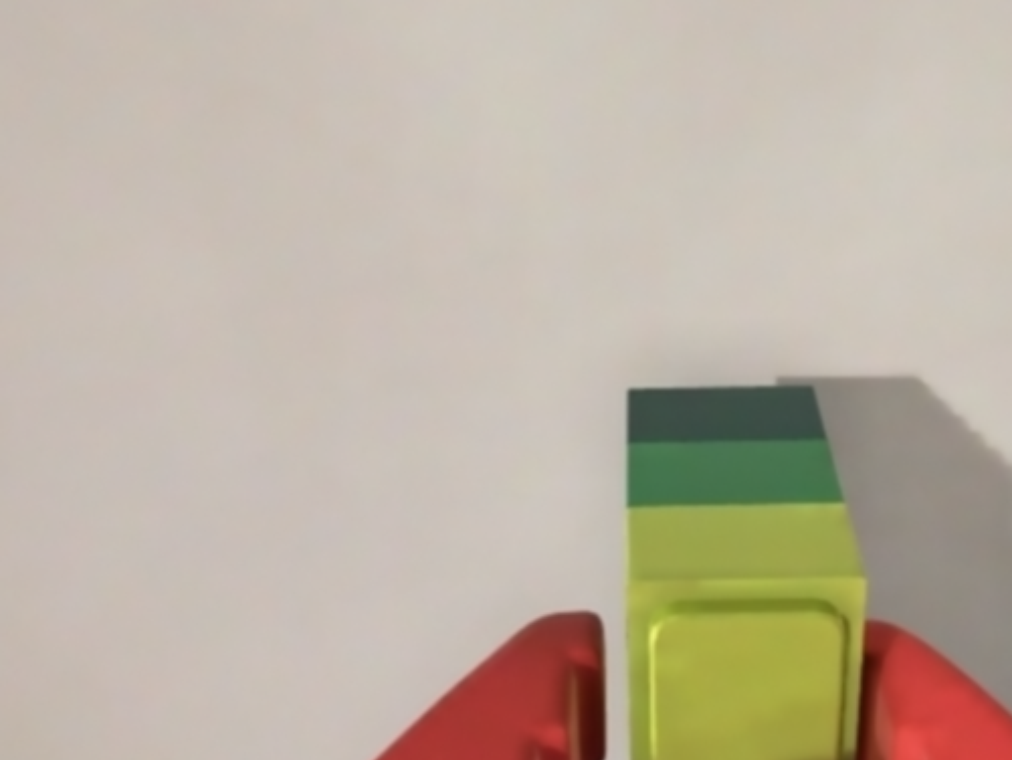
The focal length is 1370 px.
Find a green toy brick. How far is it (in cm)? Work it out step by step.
Pixel: (714, 611)
Edge pixels: (628, 660), (862, 660)
Apparent size = 862 − 628 = 234 px
Real size ≈ 1.6 cm
Depth = focal length × real size ÷ apparent size = 1370 × 1.6 ÷ 234 = 9.4 cm
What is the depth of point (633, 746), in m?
0.096
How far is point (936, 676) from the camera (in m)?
0.096
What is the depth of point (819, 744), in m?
0.093
